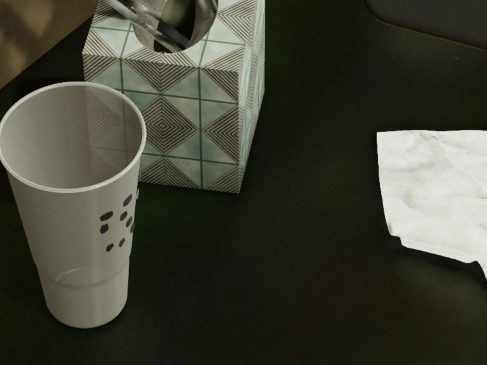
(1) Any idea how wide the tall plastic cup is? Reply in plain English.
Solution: About 0.3 feet across.
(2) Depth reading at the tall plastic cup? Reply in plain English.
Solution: I'd estimate 4.6 feet.
